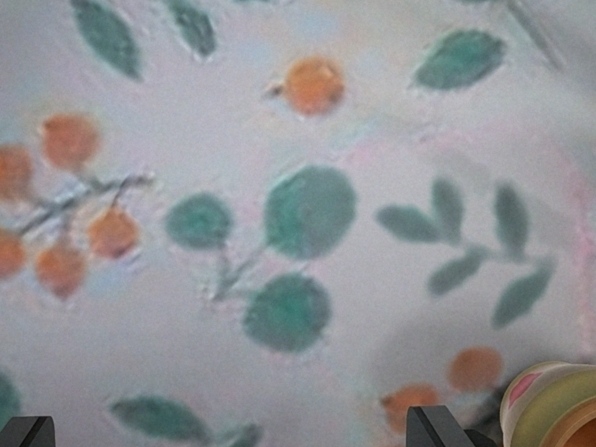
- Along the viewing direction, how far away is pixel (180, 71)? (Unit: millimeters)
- 263 mm
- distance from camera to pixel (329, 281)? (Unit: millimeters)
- 279 mm
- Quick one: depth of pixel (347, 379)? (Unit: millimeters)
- 285 mm
